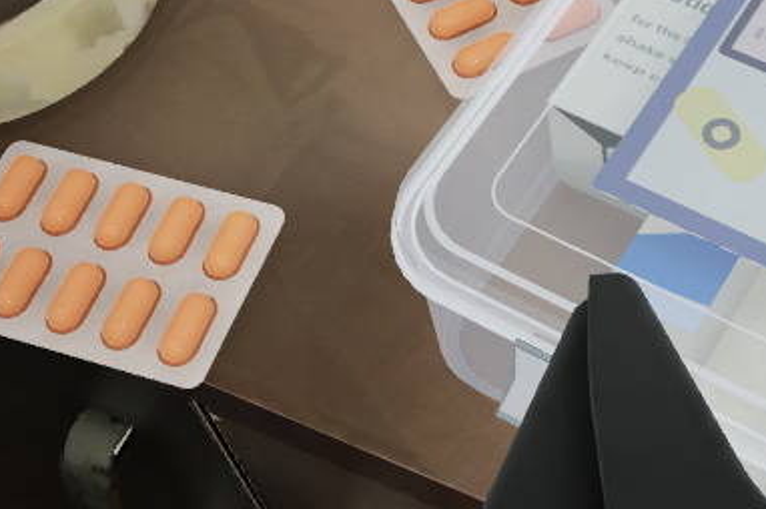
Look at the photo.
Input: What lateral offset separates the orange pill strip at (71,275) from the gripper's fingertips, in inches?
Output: Left 4.4 in.
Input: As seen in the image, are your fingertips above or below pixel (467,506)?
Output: Above.
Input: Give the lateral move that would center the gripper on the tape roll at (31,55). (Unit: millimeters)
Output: Left 128 mm.
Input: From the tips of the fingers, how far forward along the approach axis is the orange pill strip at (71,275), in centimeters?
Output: ~16.9 cm.
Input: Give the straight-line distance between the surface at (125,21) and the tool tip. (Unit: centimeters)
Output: ~28.4 cm.
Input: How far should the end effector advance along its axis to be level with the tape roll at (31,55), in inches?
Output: ~8.4 in.
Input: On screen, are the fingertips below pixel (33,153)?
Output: Yes.
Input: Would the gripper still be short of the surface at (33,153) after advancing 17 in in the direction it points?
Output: No.
